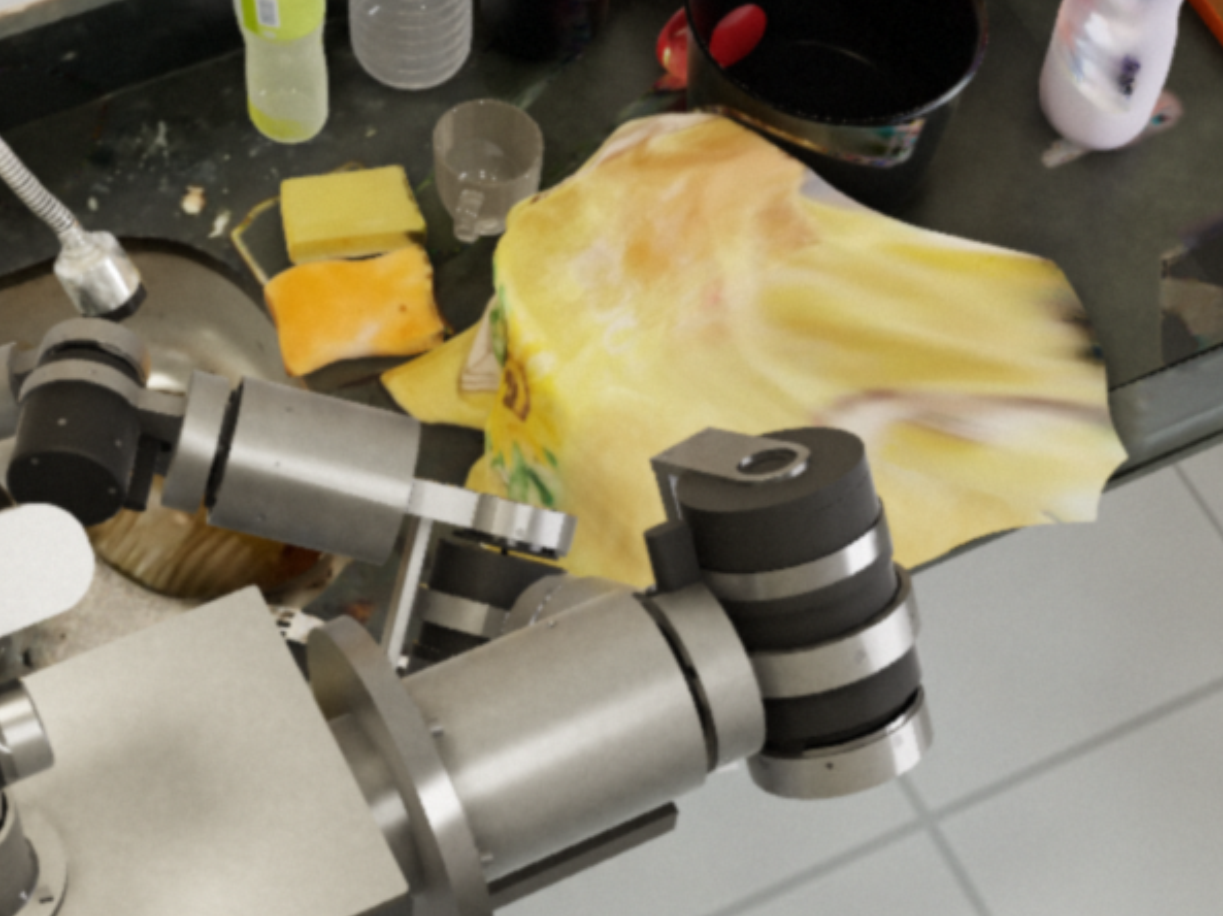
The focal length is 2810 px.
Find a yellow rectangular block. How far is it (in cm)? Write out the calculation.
Position in the image: (380, 215)
Edges: (283, 223), (416, 206)
Apparent size = √((416 − 283)² + (223 − 206)²) = 134 px
Real size ≈ 9.5 cm
Distance from the camera = focal length × real size ÷ apparent size = 2810 × 9.5 ÷ 134 = 199.2 cm
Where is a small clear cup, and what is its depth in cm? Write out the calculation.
Position in the image: (485, 133)
Edges: (488, 99), (488, 235)
Apparent size = 235 − 99 = 136 px
Real size ≈ 9.6 cm
Distance from the camera = focal length × real size ÷ apparent size = 2810 × 9.6 ÷ 136 = 198.4 cm
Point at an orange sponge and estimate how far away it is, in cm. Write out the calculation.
Position in the image: (322, 318)
Edges: (274, 323), (430, 294)
Apparent size = √((430 − 274)² + (323 − 294)²) = 159 px
Real size ≈ 11.0 cm
Distance from the camera = focal length × real size ÷ apparent size = 2810 × 11.0 ÷ 159 = 194.4 cm
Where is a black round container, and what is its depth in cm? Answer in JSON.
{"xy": [867, 34], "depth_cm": 210.8}
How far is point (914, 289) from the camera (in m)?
1.894
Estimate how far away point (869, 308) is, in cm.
186.5
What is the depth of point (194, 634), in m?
1.225
